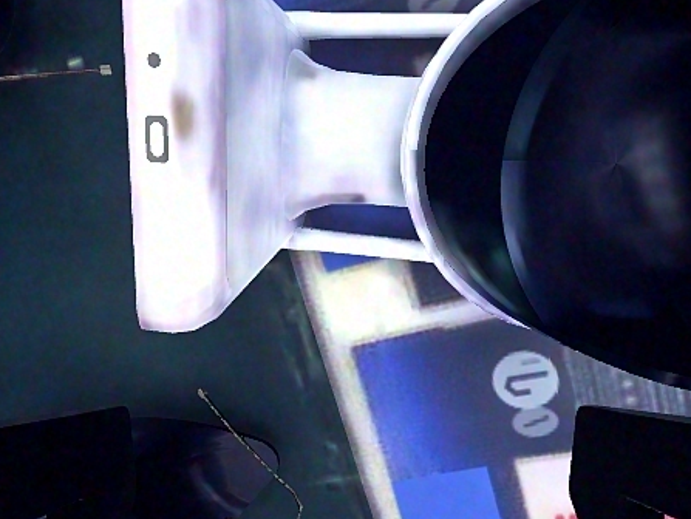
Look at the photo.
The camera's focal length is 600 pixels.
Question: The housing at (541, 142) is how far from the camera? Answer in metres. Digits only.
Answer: 0.162

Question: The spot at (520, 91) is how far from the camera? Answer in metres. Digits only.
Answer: 0.148

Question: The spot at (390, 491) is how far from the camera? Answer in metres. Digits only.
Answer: 0.311

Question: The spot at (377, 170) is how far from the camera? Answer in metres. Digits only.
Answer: 0.228

